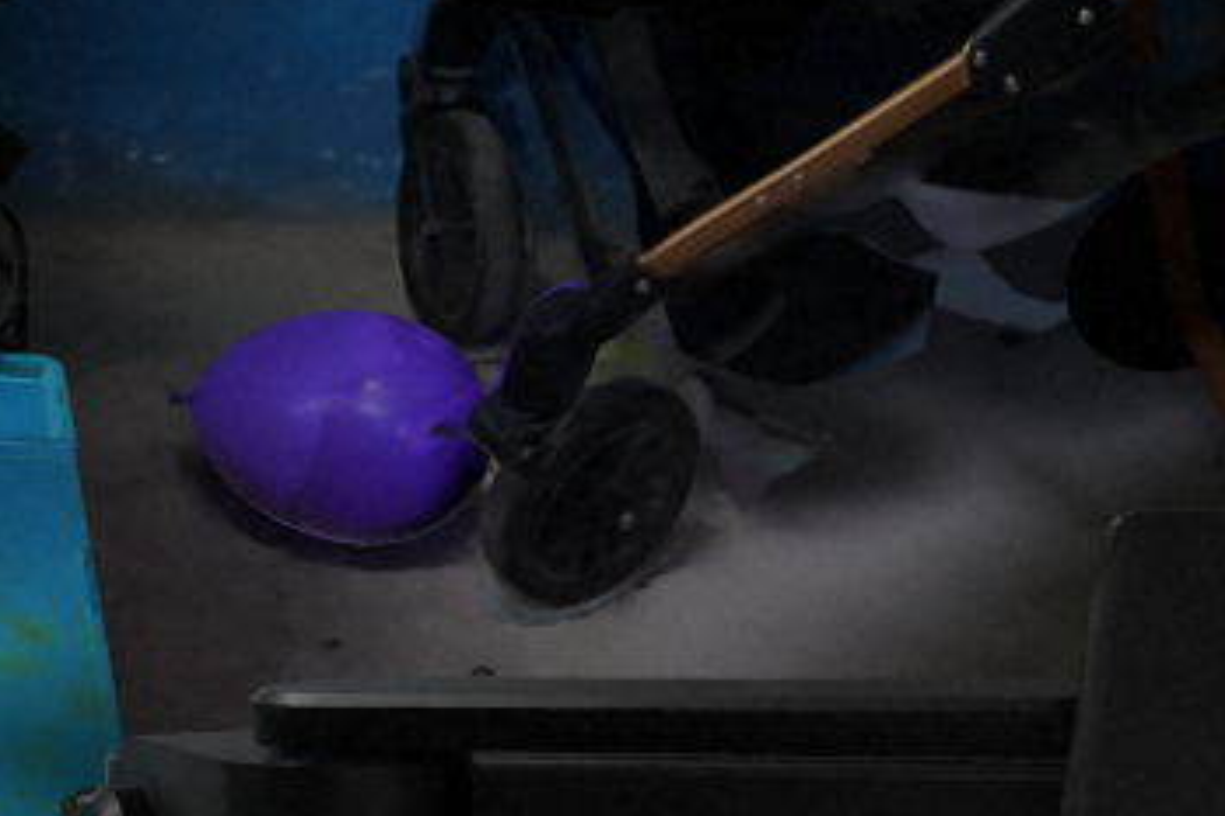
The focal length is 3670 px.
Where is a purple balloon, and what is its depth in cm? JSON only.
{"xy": [323, 386], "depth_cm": 237.8}
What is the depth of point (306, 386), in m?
2.381
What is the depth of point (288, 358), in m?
2.396
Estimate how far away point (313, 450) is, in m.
2.377
